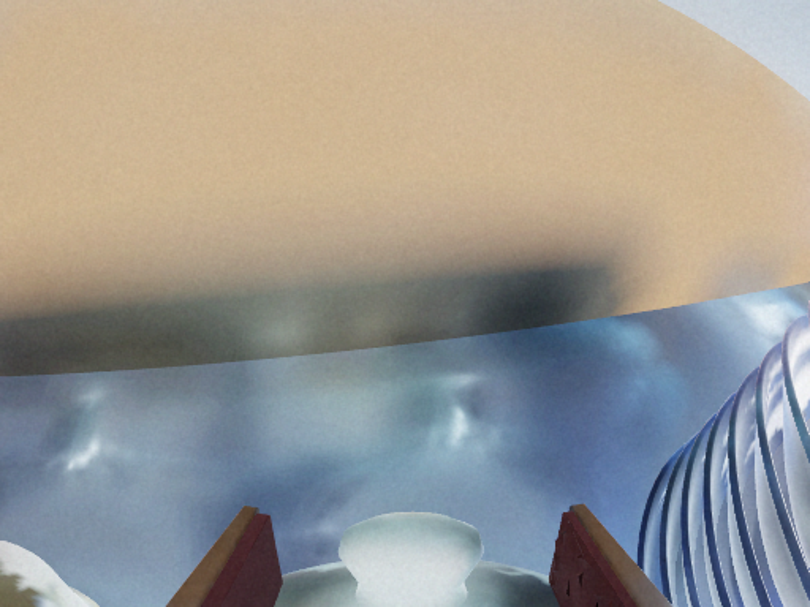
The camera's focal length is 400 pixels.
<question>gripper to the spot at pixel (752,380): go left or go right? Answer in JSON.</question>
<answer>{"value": "right"}</answer>
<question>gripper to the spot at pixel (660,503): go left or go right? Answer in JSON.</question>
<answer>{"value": "right"}</answer>
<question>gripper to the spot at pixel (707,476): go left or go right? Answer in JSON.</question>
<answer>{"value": "right"}</answer>
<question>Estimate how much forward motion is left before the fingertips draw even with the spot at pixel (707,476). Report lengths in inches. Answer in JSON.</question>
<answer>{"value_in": 1.0}</answer>
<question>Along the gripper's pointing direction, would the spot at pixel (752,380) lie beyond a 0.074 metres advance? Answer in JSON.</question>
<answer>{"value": false}</answer>
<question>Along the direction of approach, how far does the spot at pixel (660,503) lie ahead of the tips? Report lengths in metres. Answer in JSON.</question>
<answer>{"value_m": 0.069}</answer>
